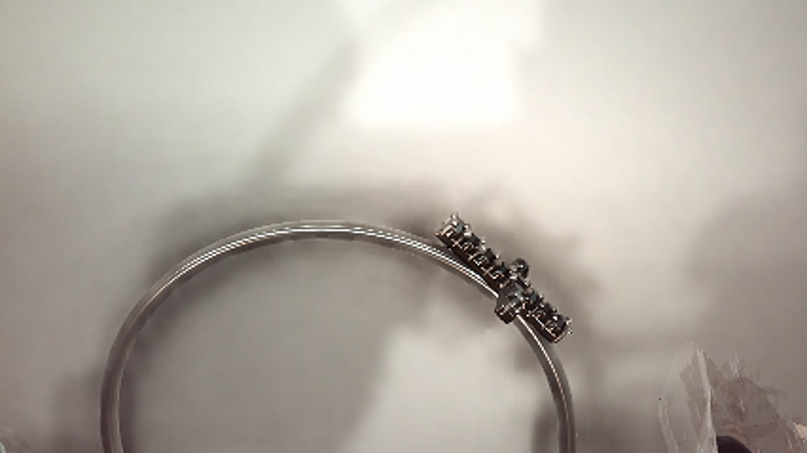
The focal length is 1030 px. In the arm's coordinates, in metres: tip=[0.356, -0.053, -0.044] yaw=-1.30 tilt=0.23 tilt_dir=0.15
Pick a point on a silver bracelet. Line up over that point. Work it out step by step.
Silver bracelet: pixel (502, 277)
Where the gripper would land: (347, 424)
Offset right in the picture ≈ 0.017 m
Offset up in the picture ≈ 0.021 m
Picture right, in the arm's axes = (cos(yaw), sin(yaw)) = (cos(-1.30), sin(-1.30)) = (0.267, -0.964)
Picture up, in the arm's axes = (-sin(yaw), cos(yaw)) = (0.964, 0.267)
Move = offset right × picture right + offset up × picture up = 0.017 × (0.267, -0.964) + 0.021 × (0.964, 0.267) = (0.025, -0.011) m
New position = tip + move = (0.356, -0.053) + (0.025, -0.011) = (0.381, -0.064) m
Distance to move = √(0.025² + (-0.011)²) = 0.027 m
Lined up to begin with (within 0.02 m)? 0.027 ≥ 0.02, so no
